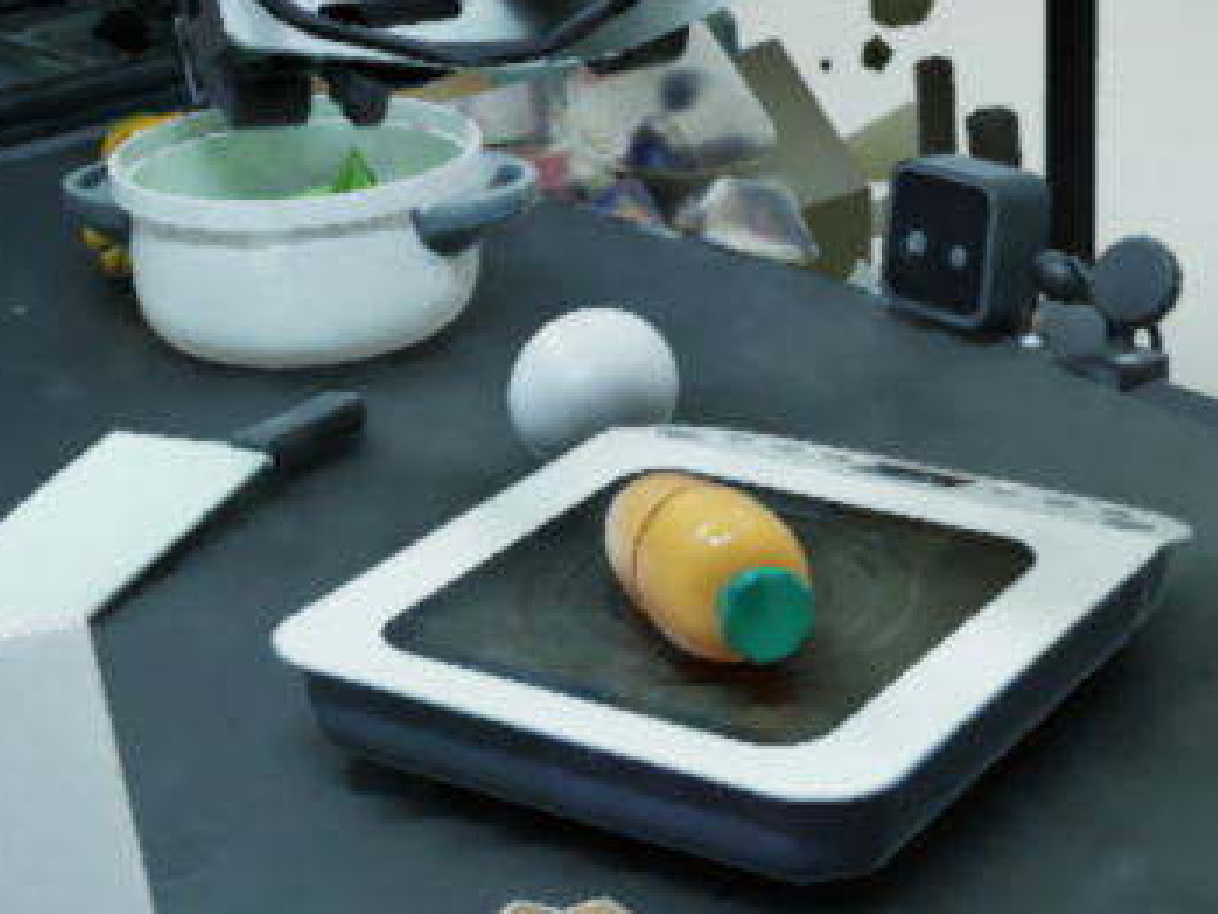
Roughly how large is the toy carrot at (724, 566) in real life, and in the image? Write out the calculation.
Actual size ~ 3.7 cm
Edges: (724, 486), (724, 660)
Size in pixels = 660 - 486 = 174 px
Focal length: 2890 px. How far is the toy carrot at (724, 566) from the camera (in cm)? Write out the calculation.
Distance = focal length * actual size / size in pixels = 2890 * 3.7 / 174 = 61.5 cm
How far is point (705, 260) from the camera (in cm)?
96.2
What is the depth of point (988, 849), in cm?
60.3
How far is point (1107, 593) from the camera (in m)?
0.64
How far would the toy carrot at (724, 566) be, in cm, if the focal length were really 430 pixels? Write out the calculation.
Distance = focal length * actual size / size in pixels = 430 * 3.7 / 174 = 9.1 cm
